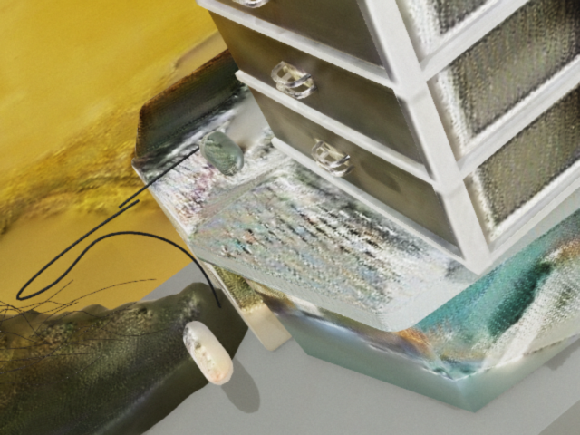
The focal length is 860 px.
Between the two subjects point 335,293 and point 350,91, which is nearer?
point 350,91

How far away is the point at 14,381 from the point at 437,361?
43.9 cm

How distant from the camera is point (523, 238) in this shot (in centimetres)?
71.1

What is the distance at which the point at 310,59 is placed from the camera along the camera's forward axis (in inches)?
26.80

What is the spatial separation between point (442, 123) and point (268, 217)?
28.2 centimetres

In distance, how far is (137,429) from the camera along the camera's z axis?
39.25 inches

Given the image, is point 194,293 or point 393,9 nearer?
point 393,9

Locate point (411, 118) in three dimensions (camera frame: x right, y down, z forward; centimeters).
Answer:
(8.2, -6.7, 58.4)

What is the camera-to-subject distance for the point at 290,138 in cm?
87.0

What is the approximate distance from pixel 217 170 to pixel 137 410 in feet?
0.938

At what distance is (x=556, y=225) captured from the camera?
74.5cm

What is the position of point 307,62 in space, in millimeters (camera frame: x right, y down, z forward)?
(14, -124, 690)

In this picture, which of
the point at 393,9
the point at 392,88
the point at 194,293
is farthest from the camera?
the point at 194,293

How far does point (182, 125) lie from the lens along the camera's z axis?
1.036 meters

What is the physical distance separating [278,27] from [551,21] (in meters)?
0.212

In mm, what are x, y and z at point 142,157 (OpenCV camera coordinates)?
(-177, -72, 1039)

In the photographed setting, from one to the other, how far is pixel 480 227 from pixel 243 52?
11.57 inches

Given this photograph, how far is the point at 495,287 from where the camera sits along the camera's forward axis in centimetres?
75.3

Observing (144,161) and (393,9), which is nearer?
(393,9)

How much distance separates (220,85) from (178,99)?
0.053 metres

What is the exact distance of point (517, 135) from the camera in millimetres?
647

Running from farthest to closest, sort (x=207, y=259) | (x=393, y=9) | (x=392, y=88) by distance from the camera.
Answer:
1. (x=207, y=259)
2. (x=392, y=88)
3. (x=393, y=9)

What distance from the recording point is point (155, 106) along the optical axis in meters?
1.017
